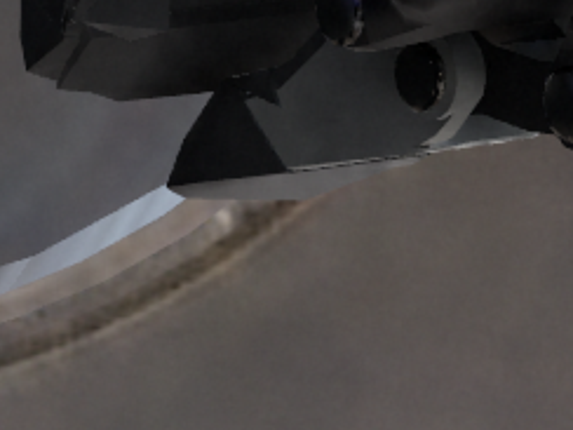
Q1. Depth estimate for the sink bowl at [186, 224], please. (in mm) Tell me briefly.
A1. I'd say 601 mm.

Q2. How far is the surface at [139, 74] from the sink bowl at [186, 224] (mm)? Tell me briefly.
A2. ~58 mm

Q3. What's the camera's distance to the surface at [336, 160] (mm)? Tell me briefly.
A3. Roughly 522 mm from the viewpoint.

